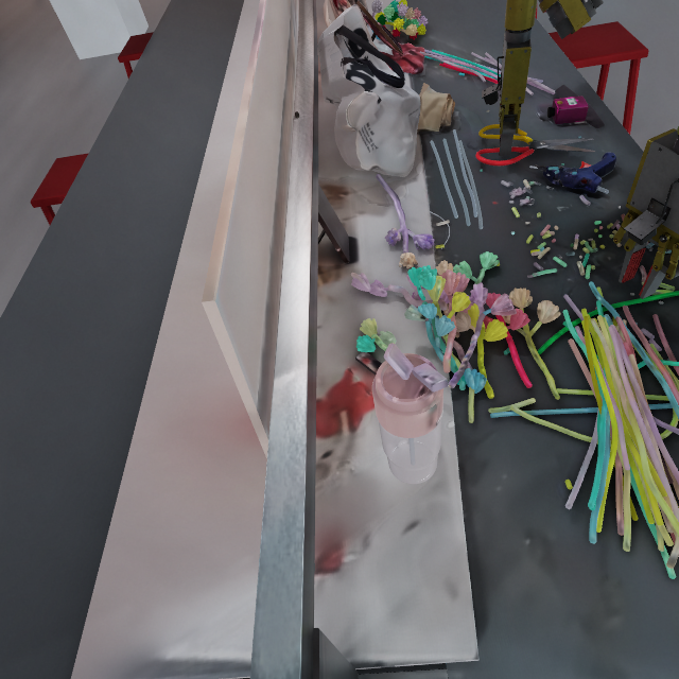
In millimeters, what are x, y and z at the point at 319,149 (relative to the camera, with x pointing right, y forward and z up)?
(-45, 1156, 440)

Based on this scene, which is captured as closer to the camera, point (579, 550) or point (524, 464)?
point (579, 550)

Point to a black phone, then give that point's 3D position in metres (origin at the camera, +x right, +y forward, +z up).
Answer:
(340, 232), at (0.001, 0.888, 0.189)

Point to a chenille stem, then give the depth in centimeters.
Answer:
[594, 362], 65.9 centimeters

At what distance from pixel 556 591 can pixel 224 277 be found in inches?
19.00

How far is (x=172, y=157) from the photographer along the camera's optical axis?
4.093 feet

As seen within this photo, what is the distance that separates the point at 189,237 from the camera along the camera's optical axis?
101.2cm

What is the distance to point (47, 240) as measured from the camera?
1094mm

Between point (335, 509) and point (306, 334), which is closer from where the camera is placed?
point (306, 334)

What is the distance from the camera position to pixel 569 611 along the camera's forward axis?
51.8cm

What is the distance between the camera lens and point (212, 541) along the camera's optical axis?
24.02 inches

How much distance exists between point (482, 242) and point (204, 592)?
69.4cm

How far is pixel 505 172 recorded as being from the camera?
101.0 centimetres

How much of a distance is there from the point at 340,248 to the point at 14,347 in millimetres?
607

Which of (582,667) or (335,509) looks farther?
(335,509)

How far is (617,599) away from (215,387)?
56.9cm

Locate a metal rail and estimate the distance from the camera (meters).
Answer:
(294, 445), 0.367 meters

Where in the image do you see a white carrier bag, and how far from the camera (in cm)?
(360,89), 89.1 cm

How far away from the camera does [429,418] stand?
0.492 m

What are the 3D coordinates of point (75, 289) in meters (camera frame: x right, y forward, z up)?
(-0.513, 0.972, 0.098)

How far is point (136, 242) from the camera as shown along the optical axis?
1.041 m
